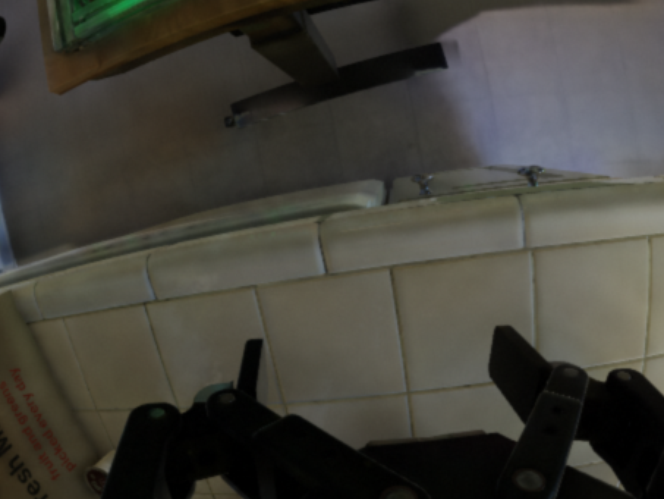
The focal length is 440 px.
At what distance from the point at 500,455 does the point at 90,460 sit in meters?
0.493

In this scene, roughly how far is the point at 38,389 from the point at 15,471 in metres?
0.097

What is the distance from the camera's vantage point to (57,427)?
1.278ft

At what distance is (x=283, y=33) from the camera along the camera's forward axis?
0.645 m

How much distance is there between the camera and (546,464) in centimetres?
7.2

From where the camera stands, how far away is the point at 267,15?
1.667 feet

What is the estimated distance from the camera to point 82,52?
486 mm

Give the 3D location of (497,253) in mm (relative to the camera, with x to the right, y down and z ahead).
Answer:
(127, 1, 321)

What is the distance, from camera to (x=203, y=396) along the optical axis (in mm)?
118

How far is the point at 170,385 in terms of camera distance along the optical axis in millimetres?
388

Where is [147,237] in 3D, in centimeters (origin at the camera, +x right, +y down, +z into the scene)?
(-19.4, -1.7, 43.6)

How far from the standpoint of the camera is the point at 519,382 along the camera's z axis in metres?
0.134

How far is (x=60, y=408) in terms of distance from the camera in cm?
40.3

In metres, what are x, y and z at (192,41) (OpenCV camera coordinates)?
(-0.182, -0.285, 0.531)

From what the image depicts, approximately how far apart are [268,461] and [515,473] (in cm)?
5.2
